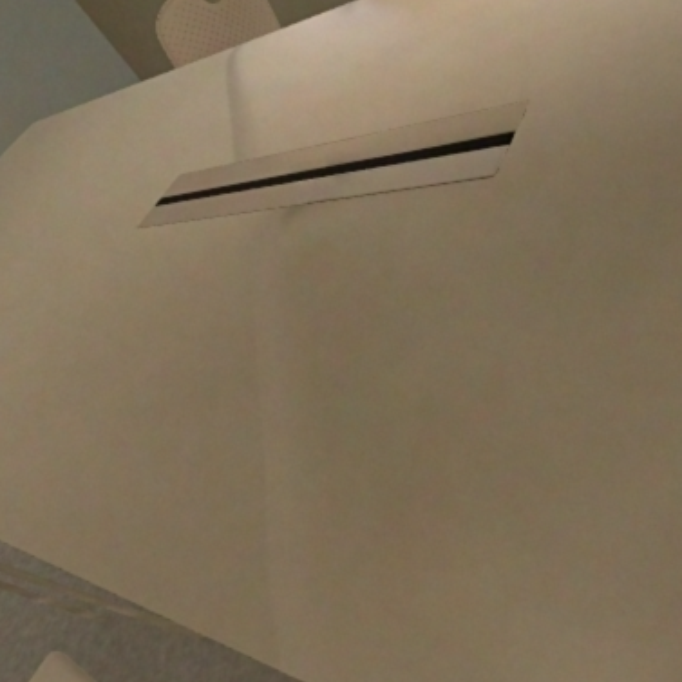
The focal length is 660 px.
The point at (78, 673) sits 107.1 cm from the camera.
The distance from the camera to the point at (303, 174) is 106.6 cm.
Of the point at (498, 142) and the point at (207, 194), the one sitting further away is the point at (207, 194).
